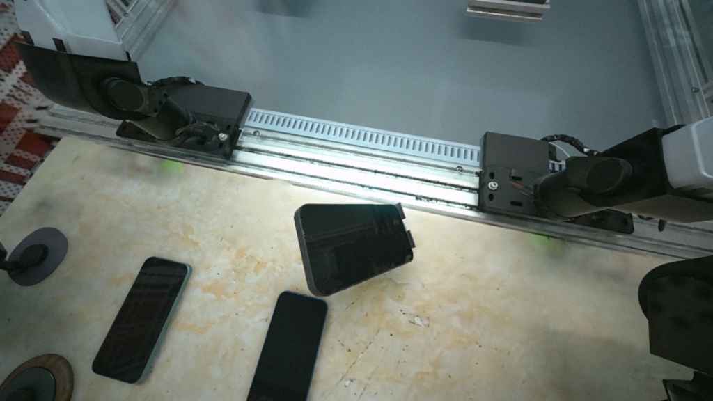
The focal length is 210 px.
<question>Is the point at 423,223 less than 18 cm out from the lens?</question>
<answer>No</answer>
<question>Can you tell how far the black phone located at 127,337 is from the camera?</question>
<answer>28.1 cm or so.</answer>
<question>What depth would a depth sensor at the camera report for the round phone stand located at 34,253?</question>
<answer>It's roughly 32.0 cm from the lens.</answer>
